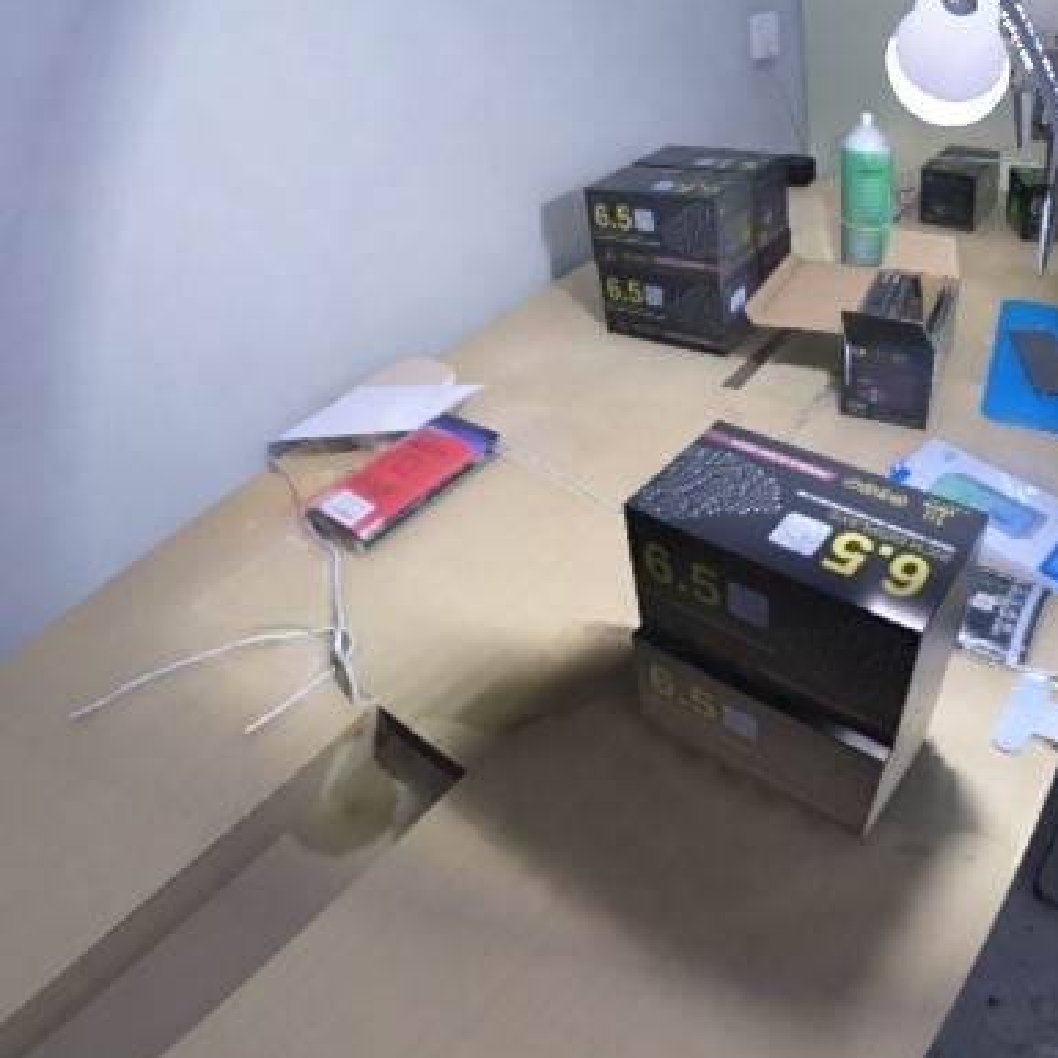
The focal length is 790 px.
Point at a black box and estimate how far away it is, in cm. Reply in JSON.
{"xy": [880, 581], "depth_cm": 34.8}
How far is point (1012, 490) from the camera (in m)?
0.642
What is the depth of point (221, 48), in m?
0.662
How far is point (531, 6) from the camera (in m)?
0.969
